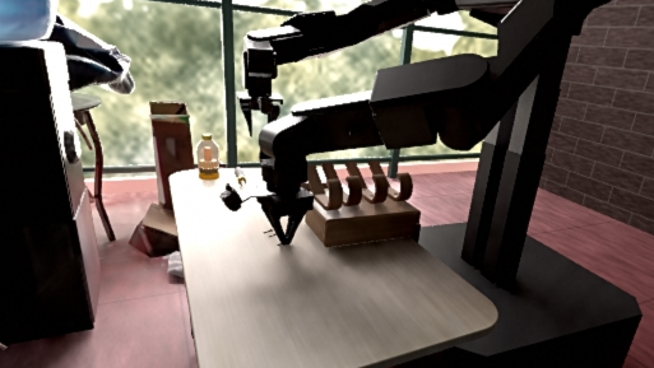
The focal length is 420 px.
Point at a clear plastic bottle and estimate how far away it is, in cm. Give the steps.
Position in the image: (208, 147)
Edges: (207, 134), (207, 180)
Apparent size = 180 - 134 = 46 px
True size ≈ 11.2 cm
Distance from the camera = focal length × true size / apparent size = 420 × 11.2 / 46 = 102.3 cm
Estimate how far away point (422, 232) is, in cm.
138.9
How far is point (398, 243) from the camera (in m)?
0.793
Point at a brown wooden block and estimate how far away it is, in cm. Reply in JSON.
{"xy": [372, 210], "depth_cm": 78.7}
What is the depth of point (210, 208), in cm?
87.4
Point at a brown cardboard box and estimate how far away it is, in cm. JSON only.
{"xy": [171, 135], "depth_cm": 170.4}
